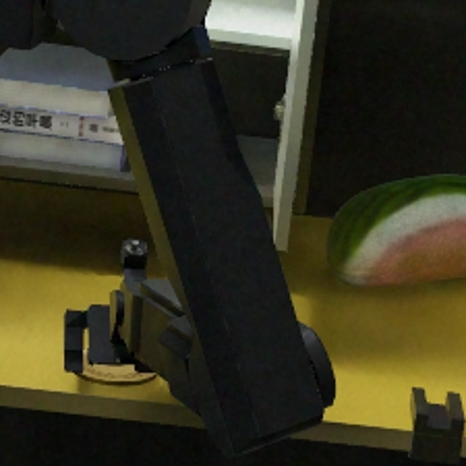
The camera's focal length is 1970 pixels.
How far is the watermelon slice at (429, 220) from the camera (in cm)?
259.5
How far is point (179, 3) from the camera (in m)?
1.63
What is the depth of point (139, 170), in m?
1.69
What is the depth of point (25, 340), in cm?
227.8
